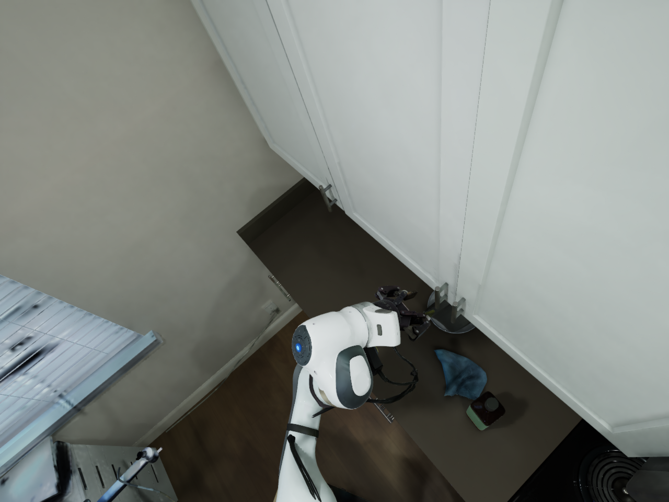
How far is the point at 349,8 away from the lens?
501mm

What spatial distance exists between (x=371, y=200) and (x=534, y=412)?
2.948ft

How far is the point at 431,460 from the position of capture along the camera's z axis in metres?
1.217

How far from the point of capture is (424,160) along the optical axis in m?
0.614

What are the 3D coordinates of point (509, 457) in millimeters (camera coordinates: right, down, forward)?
(552, 650, 1172)

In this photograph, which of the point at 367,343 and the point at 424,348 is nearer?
the point at 367,343

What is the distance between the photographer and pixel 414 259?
3.291 feet

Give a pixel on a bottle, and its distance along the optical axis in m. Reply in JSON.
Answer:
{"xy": [481, 416], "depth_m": 1.035}

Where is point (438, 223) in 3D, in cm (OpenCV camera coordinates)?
(20.5, -5.4, 73.7)

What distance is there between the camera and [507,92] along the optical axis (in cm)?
37.9

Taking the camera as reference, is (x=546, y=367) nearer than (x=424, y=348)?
Yes

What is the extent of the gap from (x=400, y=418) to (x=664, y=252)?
43.27 inches

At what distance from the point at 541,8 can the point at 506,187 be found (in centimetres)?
22.7

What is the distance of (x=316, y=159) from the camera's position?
1105 mm

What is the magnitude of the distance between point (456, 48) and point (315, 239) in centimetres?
137.5

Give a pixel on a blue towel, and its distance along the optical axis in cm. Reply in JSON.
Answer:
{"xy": [465, 384], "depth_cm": 129.3}

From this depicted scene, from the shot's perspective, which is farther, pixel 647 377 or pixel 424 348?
pixel 424 348

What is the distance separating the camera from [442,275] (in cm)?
89.4

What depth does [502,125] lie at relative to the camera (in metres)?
0.415
